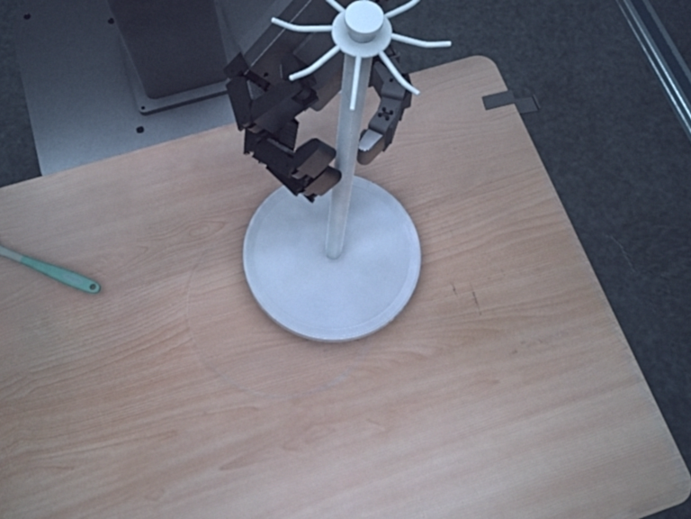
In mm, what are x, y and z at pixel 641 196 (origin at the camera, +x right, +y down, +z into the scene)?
(644, -136, 1583)

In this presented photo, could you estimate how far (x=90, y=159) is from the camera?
1.128m

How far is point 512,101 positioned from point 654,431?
0.437 meters

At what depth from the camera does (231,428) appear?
79.8 centimetres

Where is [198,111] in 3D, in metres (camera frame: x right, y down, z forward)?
(-0.237, -0.239, 1.162)

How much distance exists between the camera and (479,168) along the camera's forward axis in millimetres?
914

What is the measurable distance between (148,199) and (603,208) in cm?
105.2

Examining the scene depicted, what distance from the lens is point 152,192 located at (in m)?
0.892

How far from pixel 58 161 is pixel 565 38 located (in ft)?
3.938

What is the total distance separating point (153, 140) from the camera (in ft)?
3.748

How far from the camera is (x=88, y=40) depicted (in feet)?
3.945

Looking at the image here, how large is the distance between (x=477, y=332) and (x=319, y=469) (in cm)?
23.7

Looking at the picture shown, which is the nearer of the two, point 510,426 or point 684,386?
point 510,426

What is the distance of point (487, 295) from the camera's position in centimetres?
85.8

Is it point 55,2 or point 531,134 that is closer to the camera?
point 55,2

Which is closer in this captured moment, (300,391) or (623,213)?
(300,391)

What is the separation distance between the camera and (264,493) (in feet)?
2.545

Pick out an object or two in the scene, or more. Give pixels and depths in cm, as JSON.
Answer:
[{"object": "white hook stand", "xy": [333, 279], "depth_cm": 83.3}]
